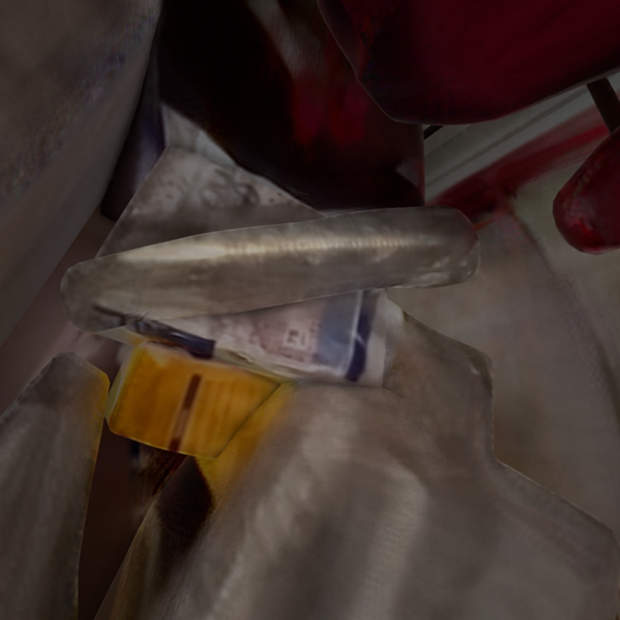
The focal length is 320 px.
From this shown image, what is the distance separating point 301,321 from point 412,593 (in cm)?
23.4

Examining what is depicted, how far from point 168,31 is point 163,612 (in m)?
0.44

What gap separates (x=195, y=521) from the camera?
0.28m

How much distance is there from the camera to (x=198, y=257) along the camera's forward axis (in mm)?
274

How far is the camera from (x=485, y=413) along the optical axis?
30.2 centimetres

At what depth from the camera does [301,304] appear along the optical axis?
348mm

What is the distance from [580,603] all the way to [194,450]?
317 mm

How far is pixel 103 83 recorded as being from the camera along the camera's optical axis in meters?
0.20

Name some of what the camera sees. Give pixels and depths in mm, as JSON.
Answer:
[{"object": "yellow package", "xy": [169, 384], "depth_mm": 324}, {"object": "whitish-grey bar", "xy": [344, 247], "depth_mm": 317}]

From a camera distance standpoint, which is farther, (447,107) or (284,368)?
(284,368)

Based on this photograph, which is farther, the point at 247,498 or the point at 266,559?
the point at 247,498

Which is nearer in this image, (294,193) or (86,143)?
(86,143)

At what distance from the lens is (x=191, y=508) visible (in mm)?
298

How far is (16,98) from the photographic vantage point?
146mm

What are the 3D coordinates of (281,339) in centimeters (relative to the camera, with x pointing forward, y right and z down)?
(32.6, -2.9, 3.0)

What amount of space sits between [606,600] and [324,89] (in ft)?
1.57

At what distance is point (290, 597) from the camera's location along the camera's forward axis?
0.23 metres

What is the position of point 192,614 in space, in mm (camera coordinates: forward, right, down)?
(224, -82, 212)
